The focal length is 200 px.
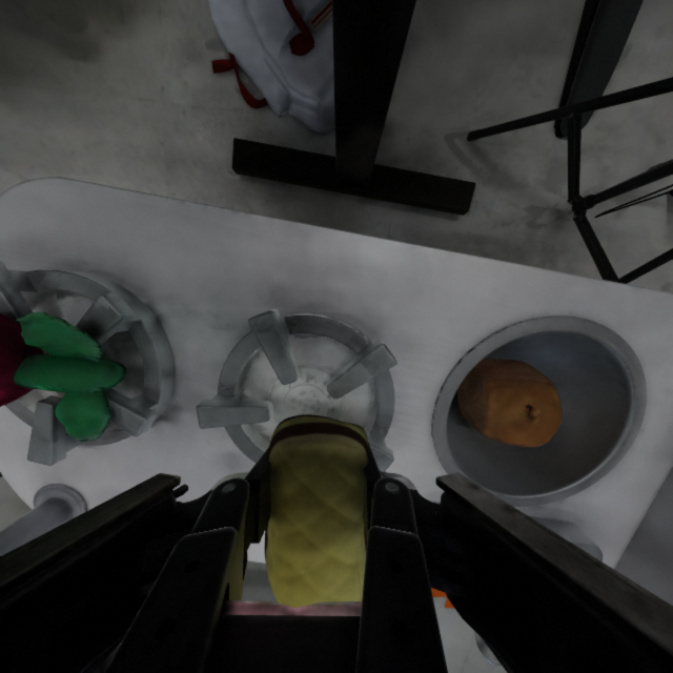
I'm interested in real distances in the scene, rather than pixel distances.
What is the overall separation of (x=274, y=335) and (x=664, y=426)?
0.313 metres

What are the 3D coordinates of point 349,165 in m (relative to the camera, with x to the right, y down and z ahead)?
(0.028, -0.362, 0.420)

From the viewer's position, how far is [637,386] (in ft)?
0.493

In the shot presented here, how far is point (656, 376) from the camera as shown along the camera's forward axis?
152mm

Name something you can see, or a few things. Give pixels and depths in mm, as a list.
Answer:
- brown round plushy [503,389]: 165 mm

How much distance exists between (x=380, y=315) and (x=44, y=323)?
0.191m

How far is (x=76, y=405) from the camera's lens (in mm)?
125

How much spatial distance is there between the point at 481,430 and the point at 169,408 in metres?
0.266

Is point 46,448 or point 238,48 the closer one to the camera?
point 46,448

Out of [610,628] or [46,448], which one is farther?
[46,448]

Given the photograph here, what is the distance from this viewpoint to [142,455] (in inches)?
6.61

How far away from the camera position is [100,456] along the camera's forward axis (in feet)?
0.552

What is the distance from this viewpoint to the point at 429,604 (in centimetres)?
3.3

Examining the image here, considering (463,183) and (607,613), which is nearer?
(607,613)

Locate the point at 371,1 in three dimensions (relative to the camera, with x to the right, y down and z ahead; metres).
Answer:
(0.033, -0.318, 0.189)

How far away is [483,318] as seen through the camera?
0.475 ft

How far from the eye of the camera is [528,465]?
19.0cm

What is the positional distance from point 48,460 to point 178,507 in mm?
172
